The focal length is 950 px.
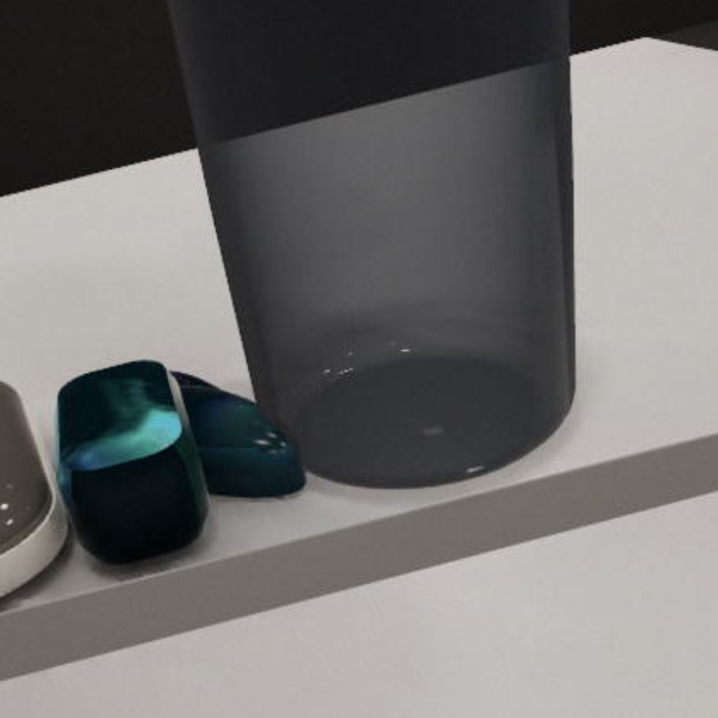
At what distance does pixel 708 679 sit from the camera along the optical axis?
157mm

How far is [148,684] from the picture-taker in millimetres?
166

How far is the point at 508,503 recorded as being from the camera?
216 millimetres

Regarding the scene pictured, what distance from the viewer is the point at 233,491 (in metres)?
0.220

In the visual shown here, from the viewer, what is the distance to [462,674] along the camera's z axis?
0.162 meters

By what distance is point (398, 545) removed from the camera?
0.697 ft

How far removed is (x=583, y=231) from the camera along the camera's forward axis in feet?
1.120
